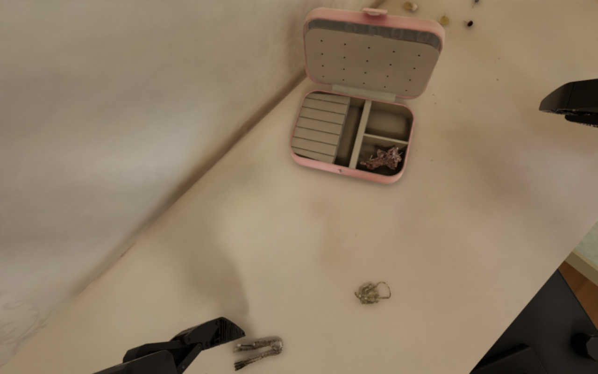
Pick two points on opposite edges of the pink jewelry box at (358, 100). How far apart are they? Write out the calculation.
Real span ≈ 19.5 cm
Edges: (342, 174), (379, 9)
Span in the image = √((379 − 342)² + (174 − 9)²) = 169 px
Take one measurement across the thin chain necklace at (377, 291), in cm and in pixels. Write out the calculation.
Real span ≈ 4.1 cm
Edges: (358, 299), (389, 287)
Span in the image = √((389 − 358)² + (299 − 287)²) = 33 px
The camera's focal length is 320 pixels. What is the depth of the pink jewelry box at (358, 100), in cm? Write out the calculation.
Depth = focal length × real span / span in the image = 320 × 19.5 / 169 = 36.9 cm
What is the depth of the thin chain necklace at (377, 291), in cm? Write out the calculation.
Depth = focal length × real span / span in the image = 320 × 4.1 / 33 = 39.8 cm
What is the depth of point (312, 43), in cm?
39.2
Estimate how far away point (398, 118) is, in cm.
46.6
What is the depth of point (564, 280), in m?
0.79
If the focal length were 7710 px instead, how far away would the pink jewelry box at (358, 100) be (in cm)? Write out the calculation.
Depth = focal length × real span / span in the image = 7710 × 19.5 / 169 = 889.6 cm
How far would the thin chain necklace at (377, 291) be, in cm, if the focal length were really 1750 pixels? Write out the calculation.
Depth = focal length × real span / span in the image = 1750 × 4.1 / 33 = 217.4 cm
